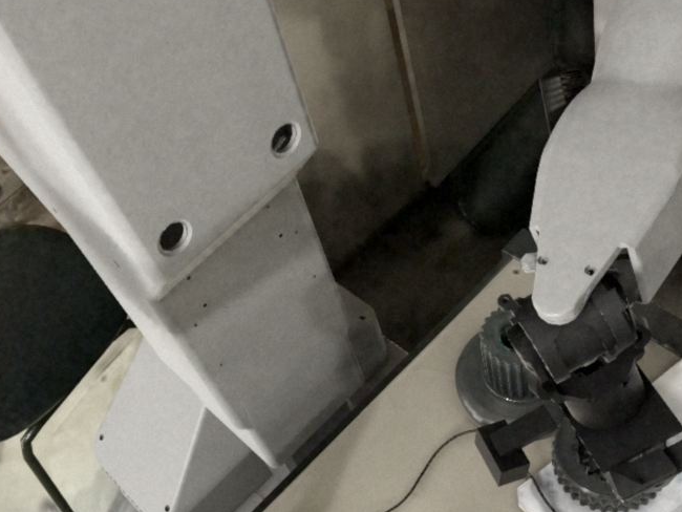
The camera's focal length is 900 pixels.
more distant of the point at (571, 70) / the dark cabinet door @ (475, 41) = point at (571, 70)
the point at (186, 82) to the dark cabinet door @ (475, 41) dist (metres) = 1.31
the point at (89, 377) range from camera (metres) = 1.94
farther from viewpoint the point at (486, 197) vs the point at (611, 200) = point at (486, 197)
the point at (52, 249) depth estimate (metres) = 1.60
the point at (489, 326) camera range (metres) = 0.85
